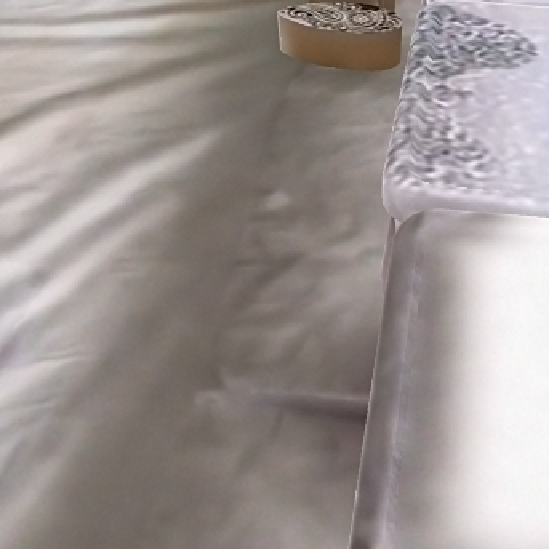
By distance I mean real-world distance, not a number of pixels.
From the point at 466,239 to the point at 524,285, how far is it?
2.5 cm

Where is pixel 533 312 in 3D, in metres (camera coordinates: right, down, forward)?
(0.076, 0.011, 0.241)

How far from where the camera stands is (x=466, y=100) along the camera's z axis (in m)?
0.320

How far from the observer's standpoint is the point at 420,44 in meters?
0.345

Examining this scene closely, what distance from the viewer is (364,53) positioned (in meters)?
0.558

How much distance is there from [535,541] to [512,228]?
103mm

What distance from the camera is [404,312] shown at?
0.795 feet

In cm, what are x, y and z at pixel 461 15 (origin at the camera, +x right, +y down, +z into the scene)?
(8.2, -11.4, 36.2)

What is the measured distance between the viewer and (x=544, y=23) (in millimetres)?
354

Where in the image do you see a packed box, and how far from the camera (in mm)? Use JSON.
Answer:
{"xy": [544, 335], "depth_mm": 235}

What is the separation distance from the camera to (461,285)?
25.1cm

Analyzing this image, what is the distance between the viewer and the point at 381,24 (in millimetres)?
552

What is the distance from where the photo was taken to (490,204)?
0.277 m

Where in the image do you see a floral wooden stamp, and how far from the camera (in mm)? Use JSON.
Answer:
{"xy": [338, 21], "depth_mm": 558}
